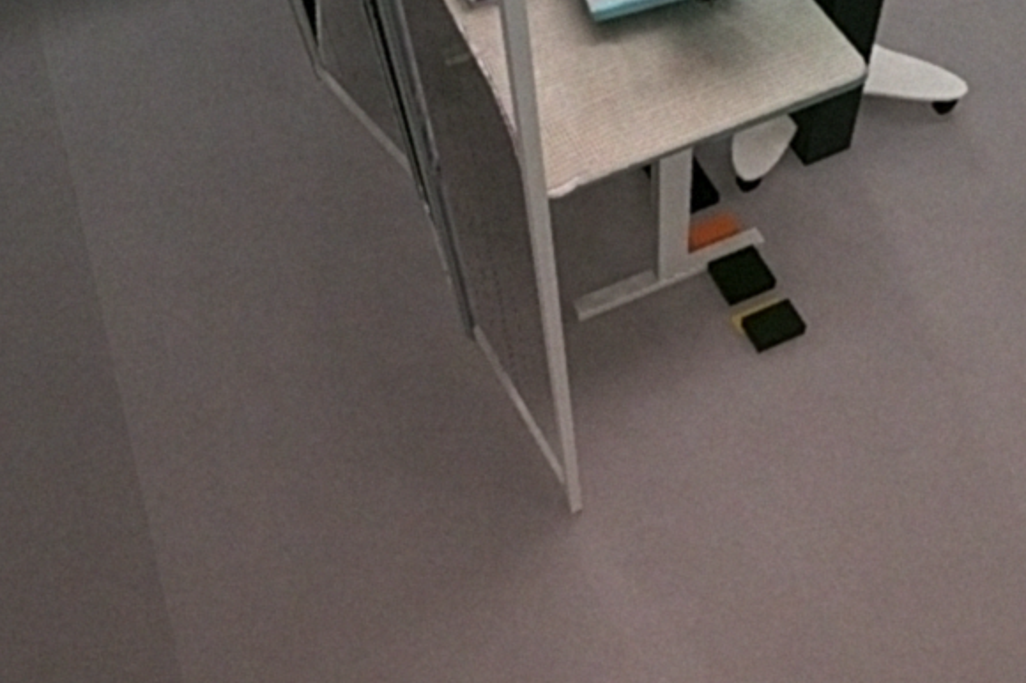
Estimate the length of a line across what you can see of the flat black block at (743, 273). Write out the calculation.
Physical size ≈ 13.3 cm
Opposite edges: (716, 285), (765, 265)
Apparent size = sqrt((765 - 716)^2 + (285 - 265)^2) = 53 px
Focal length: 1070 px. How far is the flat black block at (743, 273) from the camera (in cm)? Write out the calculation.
Distance = focal length * physical size / apparent size = 1070 * 13.3 / 53 = 268.5 cm
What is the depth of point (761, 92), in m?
2.062
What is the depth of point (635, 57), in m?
2.133
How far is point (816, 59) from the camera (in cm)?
210.5
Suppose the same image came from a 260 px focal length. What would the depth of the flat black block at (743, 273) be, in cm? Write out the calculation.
Distance = focal length * physical size / apparent size = 260 * 13.3 / 53 = 65.2 cm
